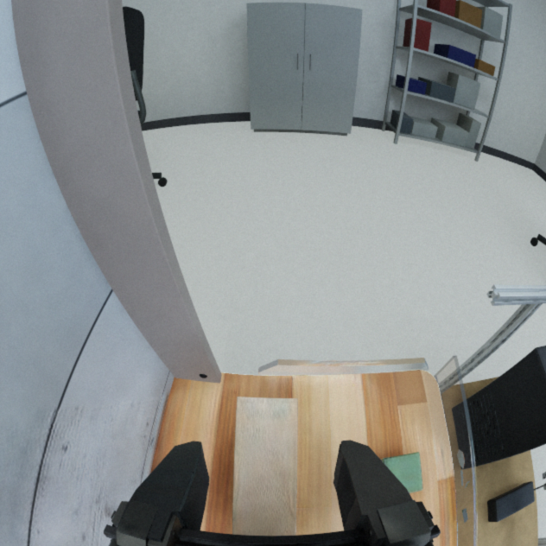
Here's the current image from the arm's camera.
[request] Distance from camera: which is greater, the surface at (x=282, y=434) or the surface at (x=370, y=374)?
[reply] surface at (x=370, y=374)
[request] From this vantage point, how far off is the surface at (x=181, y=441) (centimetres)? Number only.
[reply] 18.0
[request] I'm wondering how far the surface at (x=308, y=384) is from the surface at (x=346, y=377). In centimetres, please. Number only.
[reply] 3.4
